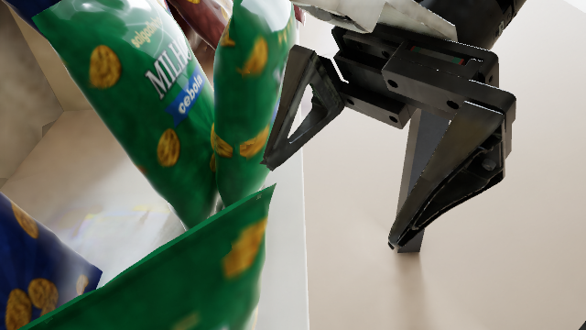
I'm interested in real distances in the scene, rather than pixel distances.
Question: The point at 412,96 and the point at 363,102: distance? A rough figure will do. Answer in a sentence.
Answer: The point at 412,96 and the point at 363,102 are 5 cm apart.

Question: Can you tell if the point at 180,56 is more than 20 cm away from the camera?
Answer: Yep

Question: Tell me how far into the scene the point at 18,314 sits, measured from the camera. A rough figure will do. Answer in a sentence.
Answer: The picture puts the point at 18,314 at a depth of 26 cm.

Question: So how far is the point at 268,143 from the point at 496,16? A rough figure will do. Answer in a sentence.
Answer: The Euclidean distance from the point at 268,143 to the point at 496,16 measures 15 cm.

